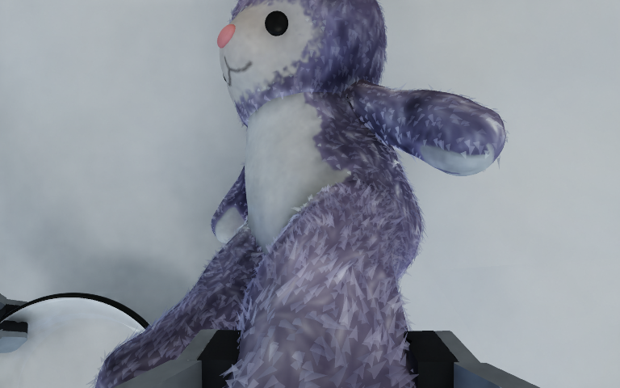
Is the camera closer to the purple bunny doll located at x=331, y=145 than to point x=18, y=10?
yes
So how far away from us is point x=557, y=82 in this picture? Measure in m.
Somewhere near 0.284 meters.
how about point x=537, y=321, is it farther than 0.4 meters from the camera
no
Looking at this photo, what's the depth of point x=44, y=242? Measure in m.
The depth is 0.286 meters.
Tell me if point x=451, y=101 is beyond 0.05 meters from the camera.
yes
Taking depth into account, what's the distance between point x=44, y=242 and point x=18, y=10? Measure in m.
About 0.241 meters, straight-line.
